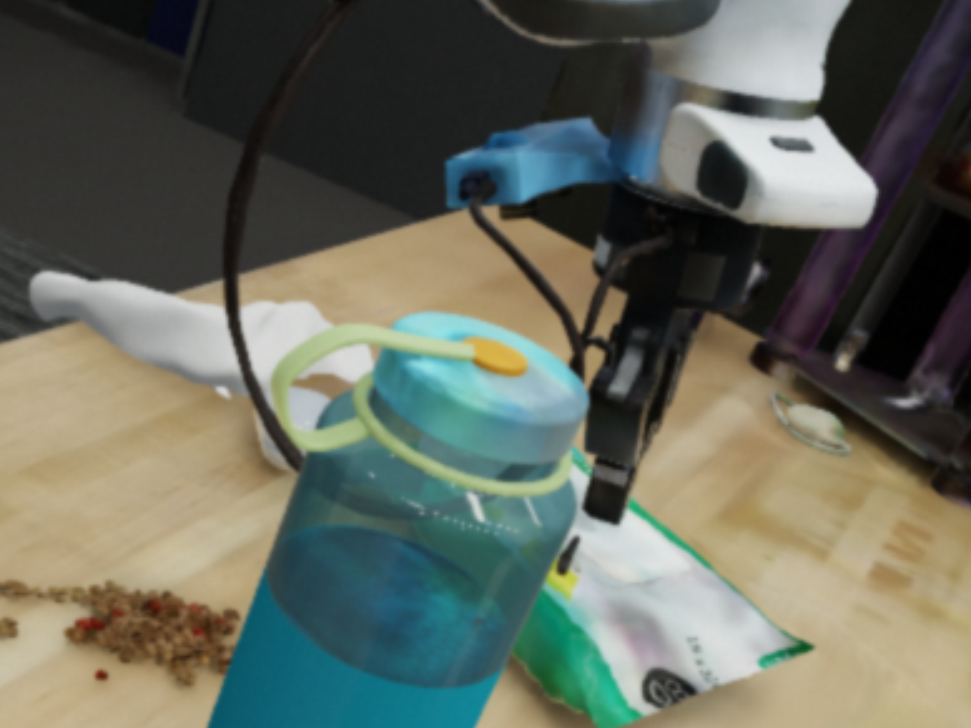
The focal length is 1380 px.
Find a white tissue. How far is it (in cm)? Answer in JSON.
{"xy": [146, 337], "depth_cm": 80.2}
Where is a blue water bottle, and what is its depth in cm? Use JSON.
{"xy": [370, 641], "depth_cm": 44.1}
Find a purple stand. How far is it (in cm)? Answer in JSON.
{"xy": [907, 136], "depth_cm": 106.5}
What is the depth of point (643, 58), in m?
0.615
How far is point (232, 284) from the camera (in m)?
0.583
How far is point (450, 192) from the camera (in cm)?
62.3
